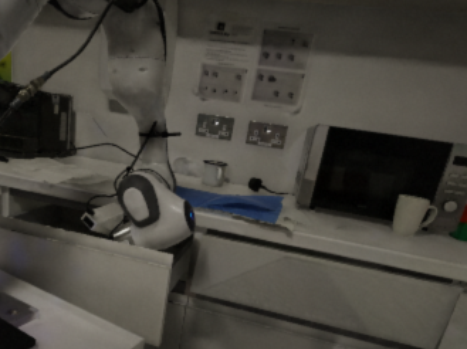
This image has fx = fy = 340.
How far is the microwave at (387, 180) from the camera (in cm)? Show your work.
Real size ≈ 23.8 cm
Endpoints: (382, 219), (395, 135)
Size in pixels = sqrt((395 - 382)^2 + (219 - 135)^2) = 85 px
Depth = focal length * real size / size in pixels = 340 * 23.8 / 85 = 95.2 cm
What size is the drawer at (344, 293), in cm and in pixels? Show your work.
Real size ≈ 59.1 cm
Endpoints: (197, 258), (448, 319)
Size in pixels = sqrt((448 - 197)^2 + (319 - 258)^2) = 258 px
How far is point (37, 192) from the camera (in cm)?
95.4
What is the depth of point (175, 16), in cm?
127.0
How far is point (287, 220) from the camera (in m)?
0.88
